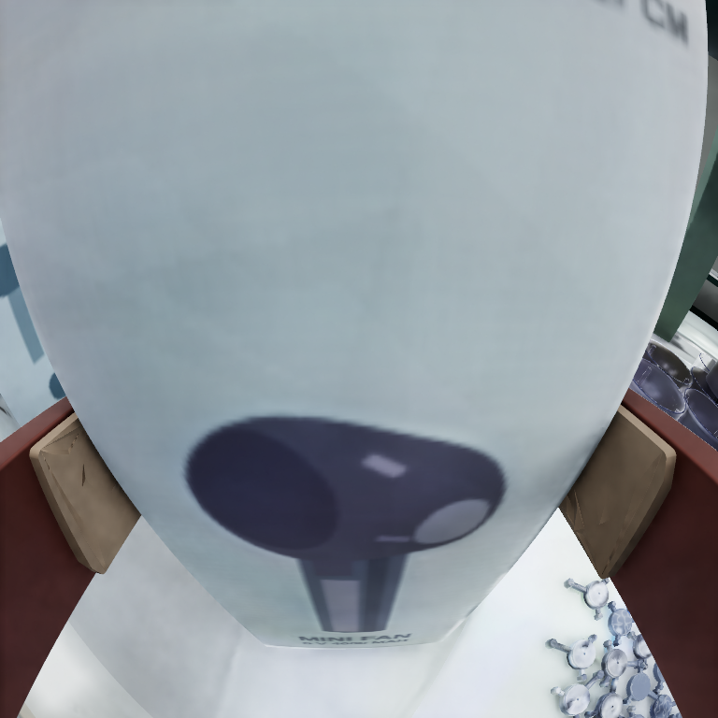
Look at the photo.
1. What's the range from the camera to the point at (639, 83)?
18 millimetres from the camera.
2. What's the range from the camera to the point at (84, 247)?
25 millimetres from the camera.
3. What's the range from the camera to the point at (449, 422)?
38 millimetres from the camera.
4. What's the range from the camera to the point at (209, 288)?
28 millimetres from the camera.
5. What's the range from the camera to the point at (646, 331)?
32 millimetres from the camera.
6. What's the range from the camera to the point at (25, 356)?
101 millimetres from the camera.
